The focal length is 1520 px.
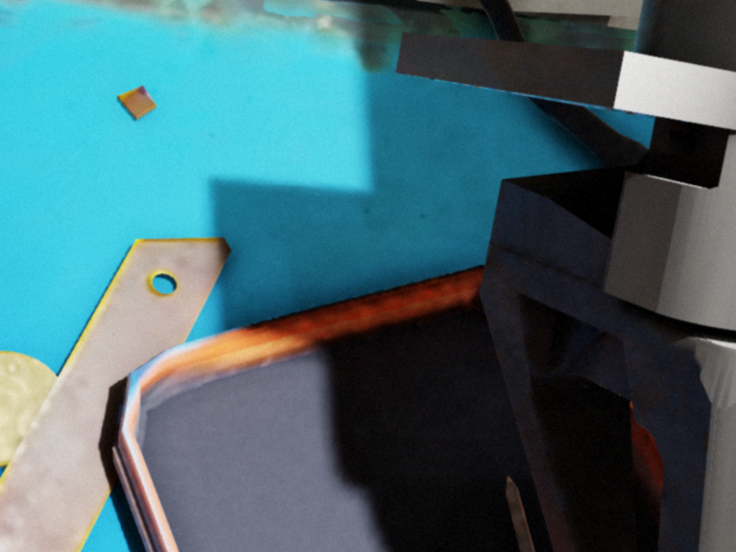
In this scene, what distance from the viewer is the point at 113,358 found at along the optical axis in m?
0.277

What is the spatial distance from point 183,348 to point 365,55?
0.317 feet

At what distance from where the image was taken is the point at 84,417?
0.270 meters

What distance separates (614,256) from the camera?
175 millimetres

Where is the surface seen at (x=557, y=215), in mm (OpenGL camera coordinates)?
(25, 8, -200)

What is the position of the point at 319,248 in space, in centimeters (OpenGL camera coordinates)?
(-1.0, 0.6, -30.1)

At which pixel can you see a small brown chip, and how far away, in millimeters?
(142, 104), 315 millimeters

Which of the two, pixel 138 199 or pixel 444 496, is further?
pixel 138 199

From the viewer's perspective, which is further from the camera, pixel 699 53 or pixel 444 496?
pixel 444 496

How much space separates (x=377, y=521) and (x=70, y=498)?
0.053 metres

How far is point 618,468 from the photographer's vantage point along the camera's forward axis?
21.4cm

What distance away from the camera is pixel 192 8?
1.103 ft

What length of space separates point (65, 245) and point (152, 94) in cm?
4.3

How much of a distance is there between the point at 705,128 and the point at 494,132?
0.159 meters

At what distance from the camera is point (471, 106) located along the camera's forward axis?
0.329 m

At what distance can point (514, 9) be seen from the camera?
26.26 inches

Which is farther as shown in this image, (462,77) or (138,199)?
(138,199)

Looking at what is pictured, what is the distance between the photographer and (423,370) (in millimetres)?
284

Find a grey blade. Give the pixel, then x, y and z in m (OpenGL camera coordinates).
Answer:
(44, 526), at (-0.055, -0.042, -0.257)
